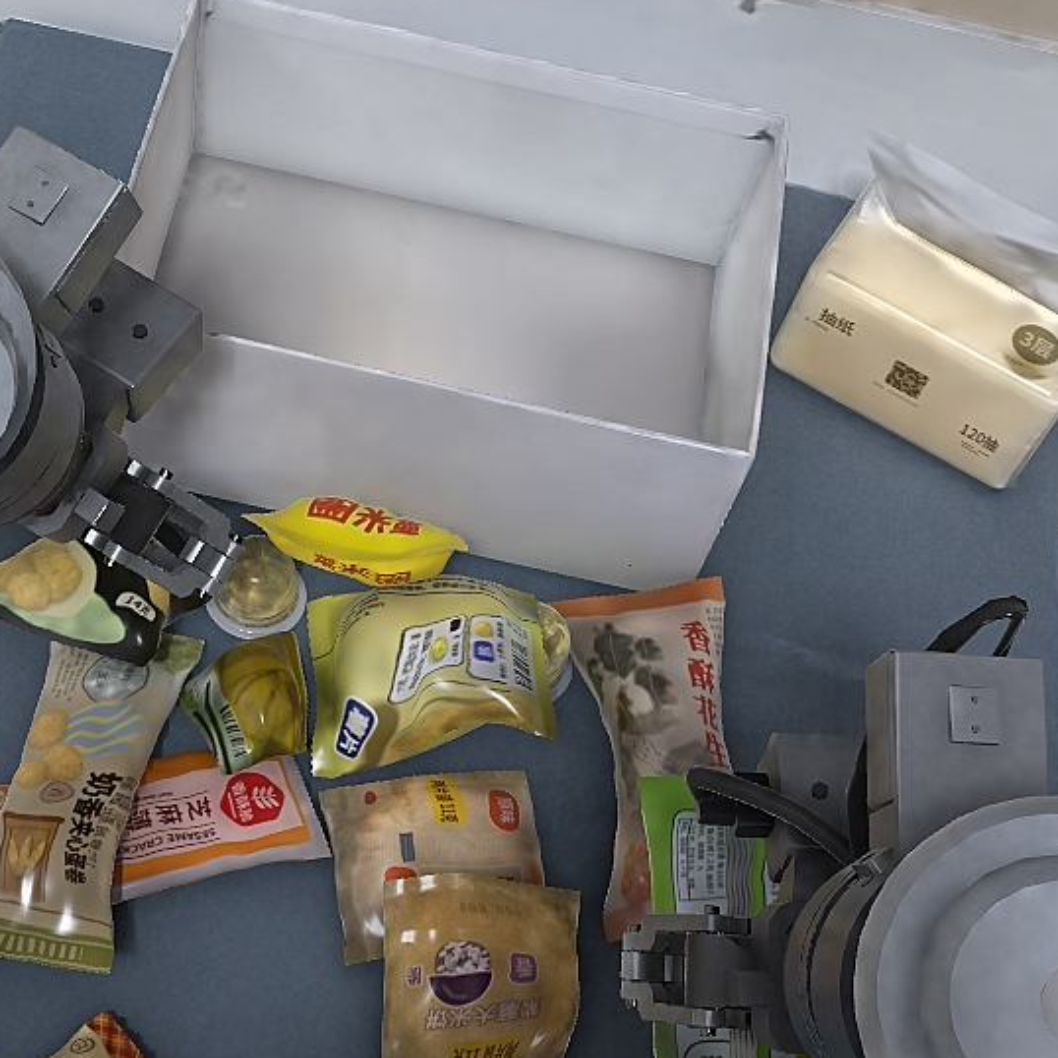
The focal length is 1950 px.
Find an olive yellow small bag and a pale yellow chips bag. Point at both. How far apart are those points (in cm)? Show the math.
Olive yellow small bag: at (262, 681), depth ≈ 83.8 cm
Pale yellow chips bag: at (404, 665), depth ≈ 83.7 cm
Difference across the image ≈ 6.1 cm
Depth difference = 83.8 - 83.7 = 0.1 cm
Distance = √(difference across the image² + depth difference²) = √(6.1² + 0.1²) = 6.1 cm
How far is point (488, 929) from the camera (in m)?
0.801
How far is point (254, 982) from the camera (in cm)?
80.6
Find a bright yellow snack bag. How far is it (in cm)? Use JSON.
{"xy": [362, 547], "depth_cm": 83.1}
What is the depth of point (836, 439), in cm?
99.0
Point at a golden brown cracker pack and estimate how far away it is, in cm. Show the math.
Position in the image: (459, 948)
Opposite edges: (383, 986), (578, 991)
Apparent size = √((578 - 383)² + (991 - 986)²) = 195 px
Actual size ≈ 8.1 cm
Distance = focal length × actual size / apparent size = 1950 × 8.1 / 195 = 81.0 cm
